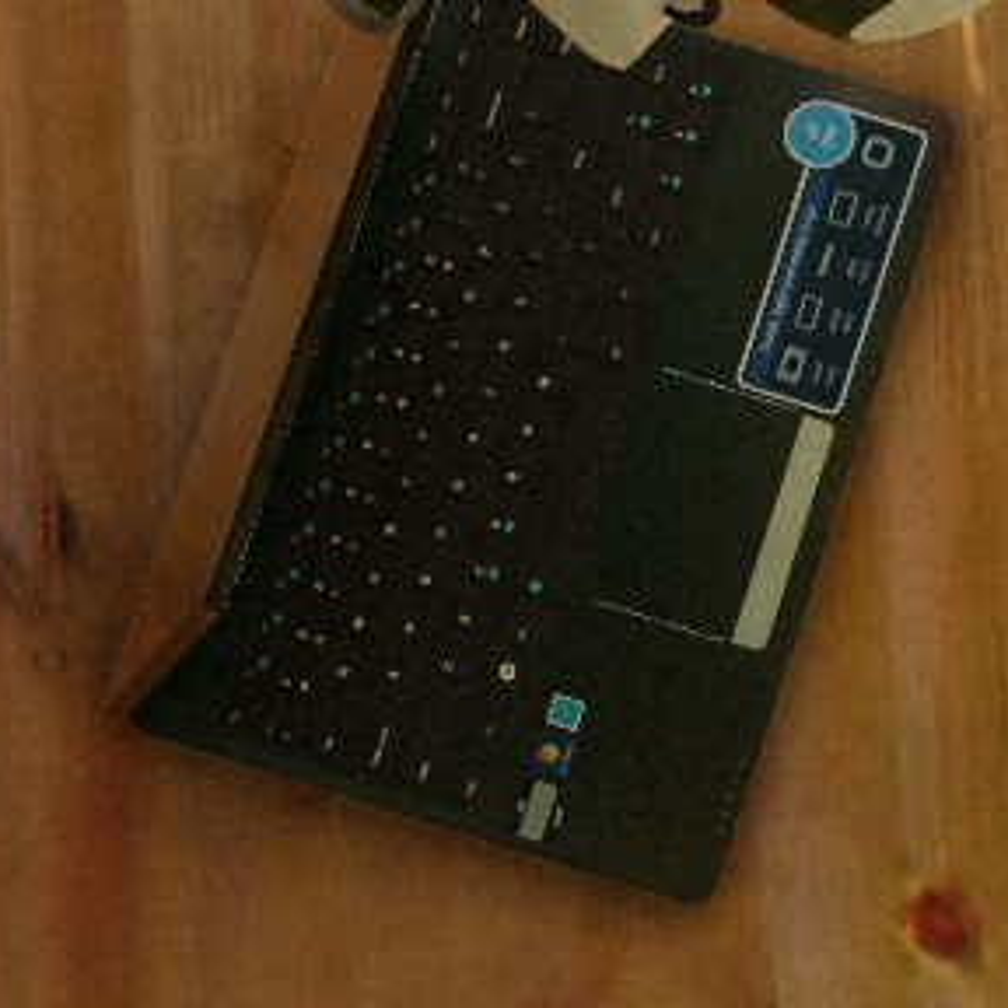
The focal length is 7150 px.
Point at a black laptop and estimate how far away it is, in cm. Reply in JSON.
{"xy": [460, 341], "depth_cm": 241.3}
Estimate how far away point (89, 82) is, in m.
2.475
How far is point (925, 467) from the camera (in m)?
2.420
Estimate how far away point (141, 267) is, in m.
2.453
